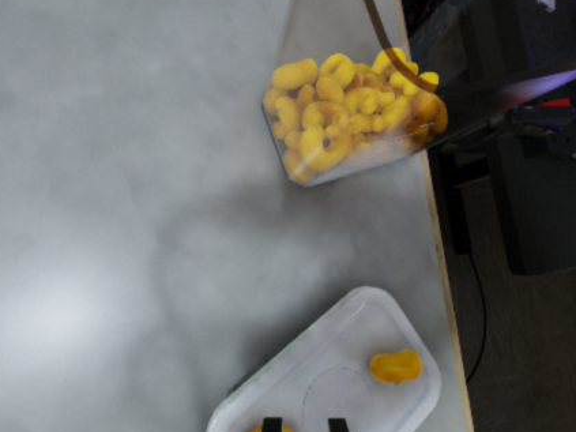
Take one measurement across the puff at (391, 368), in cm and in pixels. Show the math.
Physical size: about 3.3 cm
Edge pixels: (371, 373), (422, 362)
Size in the image = sqrt((422 - 371)^2 + (373 - 362)^2) = 52 px
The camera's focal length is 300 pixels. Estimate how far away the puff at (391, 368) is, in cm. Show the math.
Distance from the camera = focal length * physical size / size in the image = 300 * 3.3 / 52 = 19.0 cm
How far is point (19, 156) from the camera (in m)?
0.19
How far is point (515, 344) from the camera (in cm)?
126.4
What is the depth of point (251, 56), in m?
0.26
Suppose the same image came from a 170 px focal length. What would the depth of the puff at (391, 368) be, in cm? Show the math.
Distance from the camera = focal length * physical size / size in the image = 170 * 3.3 / 52 = 10.8 cm
